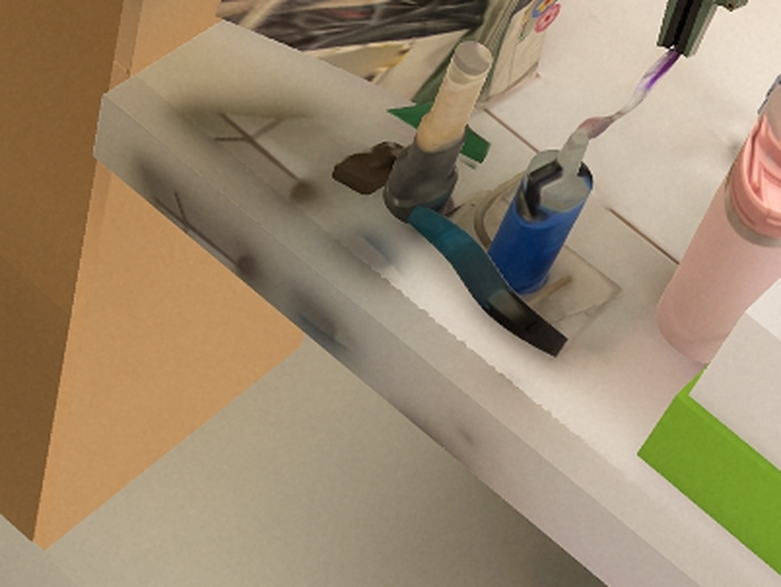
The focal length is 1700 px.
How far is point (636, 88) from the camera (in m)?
1.436
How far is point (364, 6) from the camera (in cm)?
135.8
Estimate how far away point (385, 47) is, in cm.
137.5
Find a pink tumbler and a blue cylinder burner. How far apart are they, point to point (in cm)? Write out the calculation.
Pink tumbler: at (768, 179), depth ~ 117.4 cm
Blue cylinder burner: at (527, 247), depth ~ 126.7 cm
Gap across the image ~ 16.4 cm
Depth gap = 126.7 - 117.4 = 9.3 cm
Straight-line distance = sqrt(gap across the image**2 + depth gap**2) = sqrt(16.4**2 + 9.3**2) = 18.9 cm
